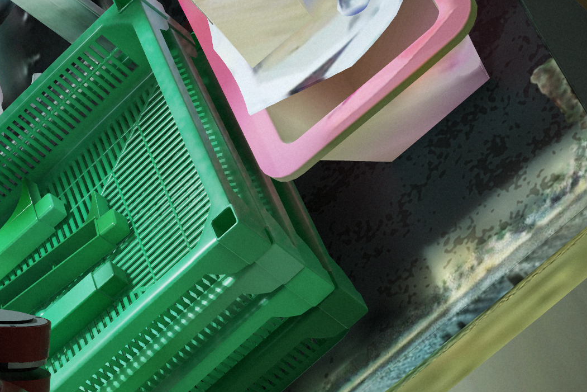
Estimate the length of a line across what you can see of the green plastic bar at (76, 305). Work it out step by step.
True span ≈ 2.8 cm
Edge pixels: (66, 293), (91, 322)
Span in the image = √((91 - 66)² + (322 - 293)²) = 38 px
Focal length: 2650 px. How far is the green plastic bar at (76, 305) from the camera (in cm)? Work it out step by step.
Distance from the camera = focal length × true span / span in the image = 2650 × 2.8 / 38 = 195.3 cm
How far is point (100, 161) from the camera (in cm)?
210.0
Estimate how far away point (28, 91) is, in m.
2.052
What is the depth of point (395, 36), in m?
2.066
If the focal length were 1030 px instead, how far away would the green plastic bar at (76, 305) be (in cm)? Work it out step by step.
Distance from the camera = focal length × true span / span in the image = 1030 × 2.8 / 38 = 75.9 cm
